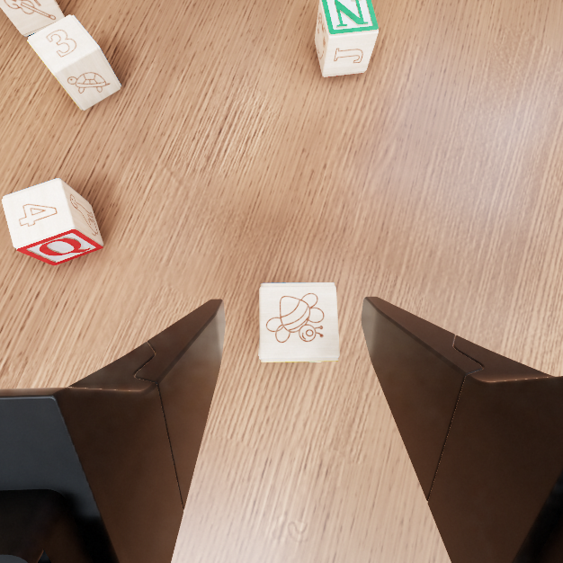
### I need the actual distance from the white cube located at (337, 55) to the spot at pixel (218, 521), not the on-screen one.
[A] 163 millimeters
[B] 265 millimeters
B

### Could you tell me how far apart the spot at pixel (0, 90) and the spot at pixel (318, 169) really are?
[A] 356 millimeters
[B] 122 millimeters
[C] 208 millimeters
C

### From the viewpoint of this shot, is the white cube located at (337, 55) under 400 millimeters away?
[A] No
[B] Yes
B

